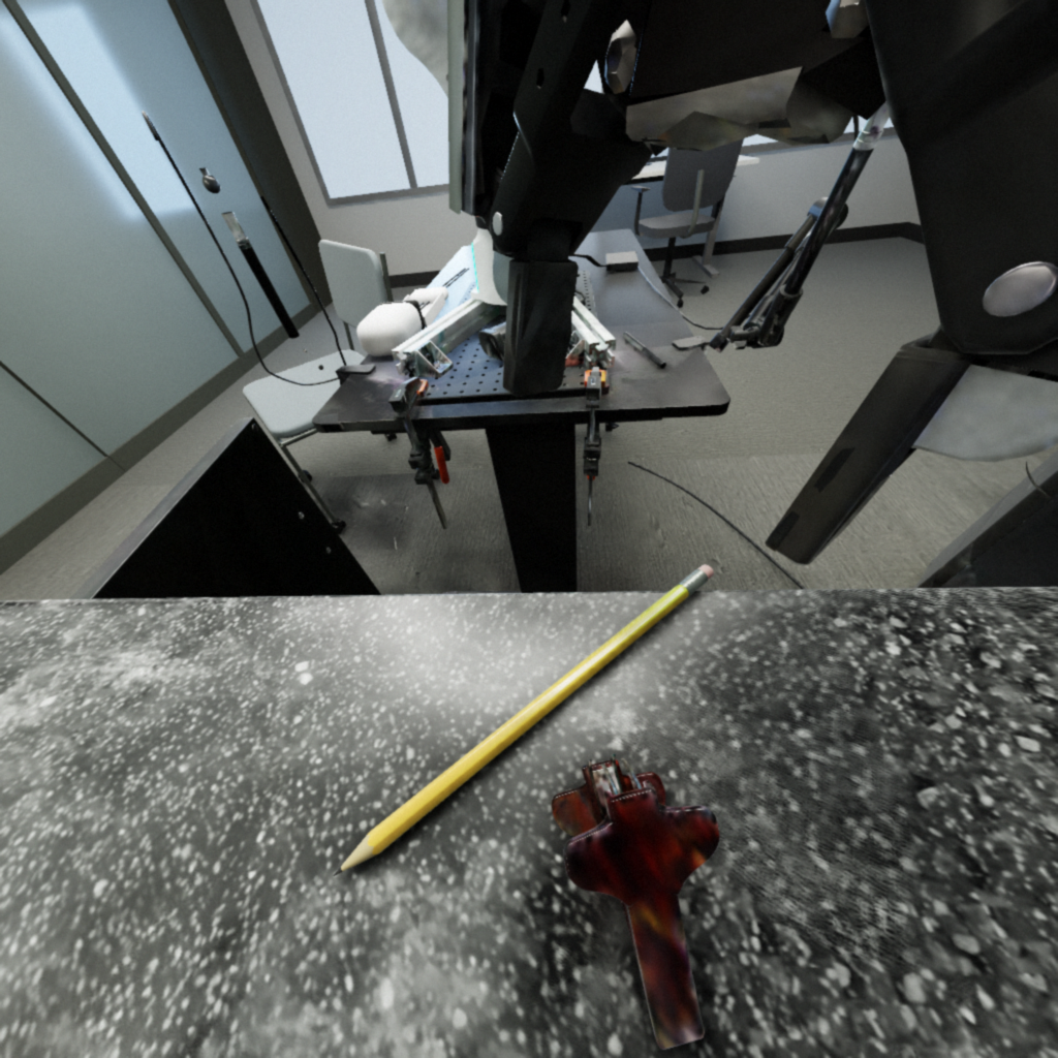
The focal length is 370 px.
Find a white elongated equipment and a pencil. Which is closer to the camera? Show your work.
White elongated equipment: pixel (400, 325), depth ≈ 65.5 cm
Pencil: pixel (376, 846), depth ≈ 12.2 cm
Comparison: 12.2 < 65.5
Closer to the camera: pencil
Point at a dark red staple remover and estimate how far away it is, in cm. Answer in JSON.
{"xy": [652, 852], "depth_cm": 9.0}
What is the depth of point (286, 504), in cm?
48.3
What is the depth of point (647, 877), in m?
0.090
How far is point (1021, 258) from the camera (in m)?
0.038
